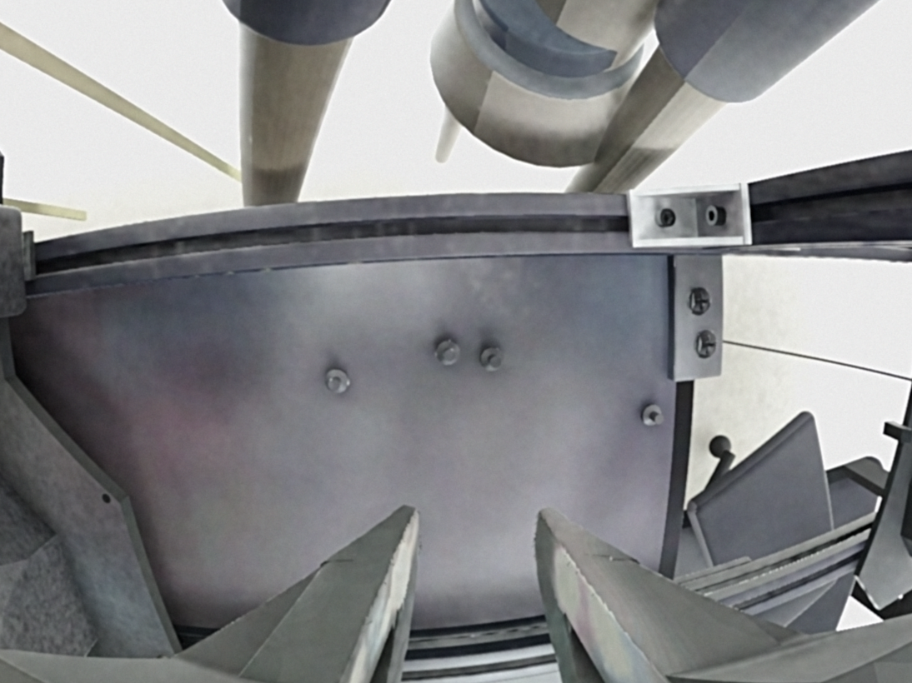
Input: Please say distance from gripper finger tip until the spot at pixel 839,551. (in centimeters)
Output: 23.4 cm
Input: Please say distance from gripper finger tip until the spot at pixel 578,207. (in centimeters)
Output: 10.7 cm
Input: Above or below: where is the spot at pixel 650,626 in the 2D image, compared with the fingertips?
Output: below
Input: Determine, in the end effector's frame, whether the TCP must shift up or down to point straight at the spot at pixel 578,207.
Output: up
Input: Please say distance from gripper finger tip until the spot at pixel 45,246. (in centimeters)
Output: 17.3 cm
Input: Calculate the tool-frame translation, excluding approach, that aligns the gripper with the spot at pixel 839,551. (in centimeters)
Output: right: 20.2 cm, then down: 8.7 cm
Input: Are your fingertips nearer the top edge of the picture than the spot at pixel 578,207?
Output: no
